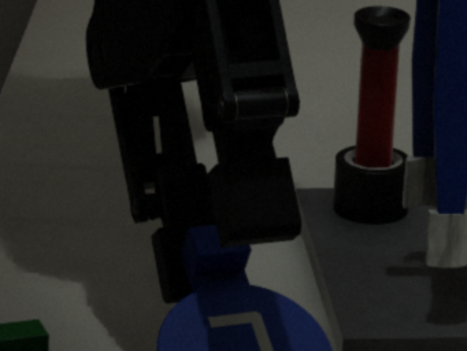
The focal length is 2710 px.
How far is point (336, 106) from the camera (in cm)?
88.9
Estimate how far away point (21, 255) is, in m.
0.770
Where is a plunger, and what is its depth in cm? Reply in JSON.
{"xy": [384, 55], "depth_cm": 76.7}
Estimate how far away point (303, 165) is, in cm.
84.1
